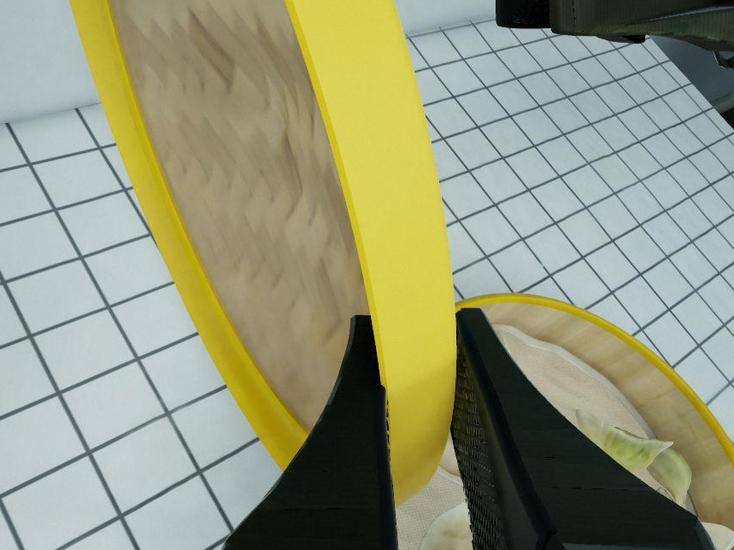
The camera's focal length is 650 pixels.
The distance between the camera and the spot at pixel <348, 324> comes out to 20.1 centimeters.
The spot at pixel <242, 57> lies at roughly 22.5 centimeters from the camera.
A straight line from the spot at pixel <242, 57> to the spot at pixel <233, 221> would be 8.3 centimeters long.
